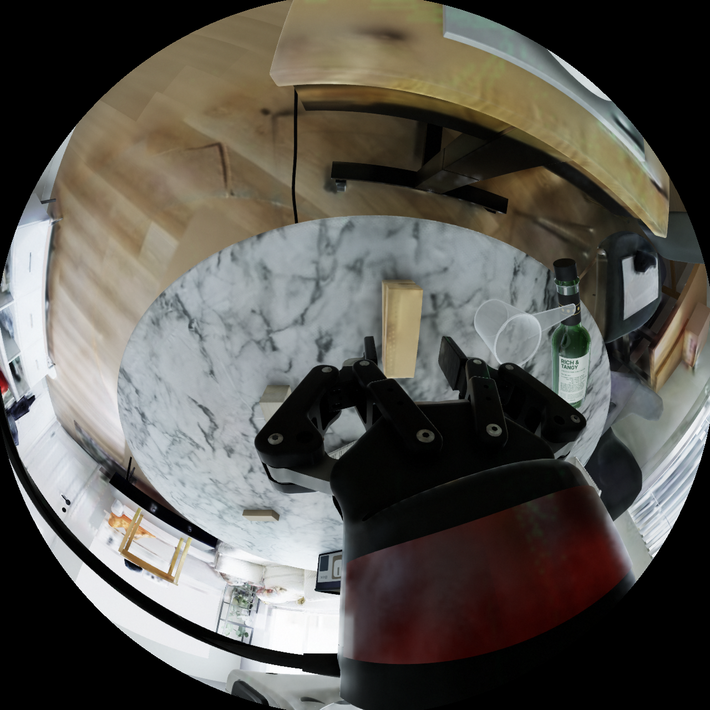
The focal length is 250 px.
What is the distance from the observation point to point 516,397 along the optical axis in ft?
0.39

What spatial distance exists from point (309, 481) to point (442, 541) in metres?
0.06

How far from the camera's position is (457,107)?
160 mm

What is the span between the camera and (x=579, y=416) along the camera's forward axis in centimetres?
7.6

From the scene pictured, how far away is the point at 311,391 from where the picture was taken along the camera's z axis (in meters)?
0.10

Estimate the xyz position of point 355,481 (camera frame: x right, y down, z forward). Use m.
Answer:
(0.000, 0.037, 0.066)

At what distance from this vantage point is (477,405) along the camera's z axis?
8.6 cm

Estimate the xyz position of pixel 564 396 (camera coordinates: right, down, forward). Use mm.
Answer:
(235, 46, 206)

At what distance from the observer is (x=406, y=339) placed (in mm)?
187

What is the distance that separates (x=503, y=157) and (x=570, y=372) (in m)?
0.32

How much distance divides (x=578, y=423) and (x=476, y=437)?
0.05 m

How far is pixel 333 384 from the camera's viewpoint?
0.371ft

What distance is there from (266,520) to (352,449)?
0.45 m

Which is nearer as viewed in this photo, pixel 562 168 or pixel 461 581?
pixel 461 581

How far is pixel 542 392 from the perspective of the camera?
9.5 centimetres

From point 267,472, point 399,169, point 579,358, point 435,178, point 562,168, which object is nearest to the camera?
point 267,472

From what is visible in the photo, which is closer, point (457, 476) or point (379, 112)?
point (457, 476)
